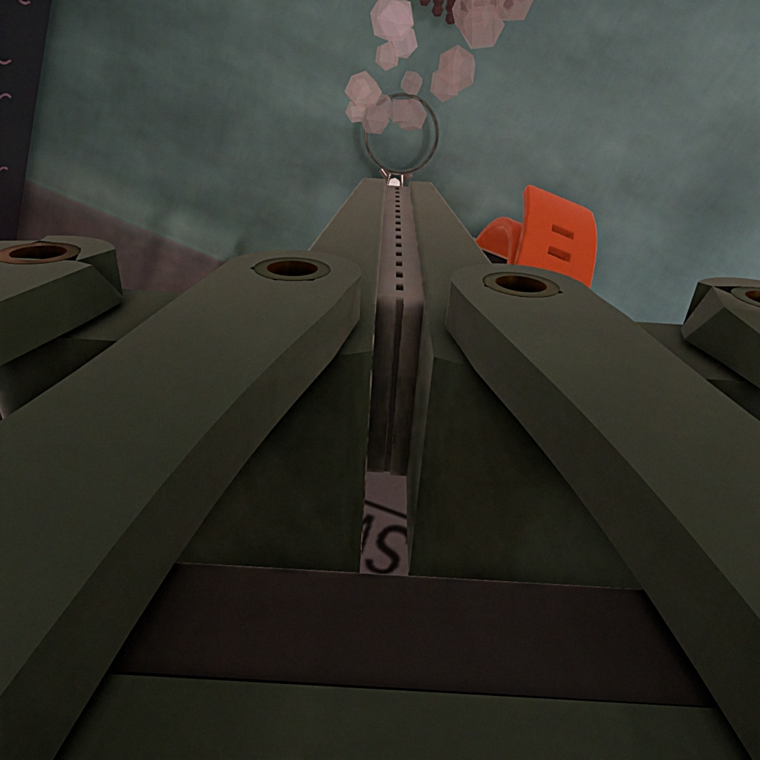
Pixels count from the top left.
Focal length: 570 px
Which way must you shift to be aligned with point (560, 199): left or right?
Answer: The answer is right.
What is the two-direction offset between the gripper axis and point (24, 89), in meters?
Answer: It's 0.09 meters to the left and 0.03 meters up.
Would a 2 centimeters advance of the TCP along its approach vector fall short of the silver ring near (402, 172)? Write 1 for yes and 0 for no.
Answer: 1
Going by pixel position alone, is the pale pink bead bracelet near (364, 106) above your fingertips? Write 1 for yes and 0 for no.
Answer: 1.
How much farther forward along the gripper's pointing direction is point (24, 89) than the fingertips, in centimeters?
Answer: Still 4 centimeters.
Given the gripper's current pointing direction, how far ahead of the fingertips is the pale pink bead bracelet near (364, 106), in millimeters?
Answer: Close to 33 millimeters.
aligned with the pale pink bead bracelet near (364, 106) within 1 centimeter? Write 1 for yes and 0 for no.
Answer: 0
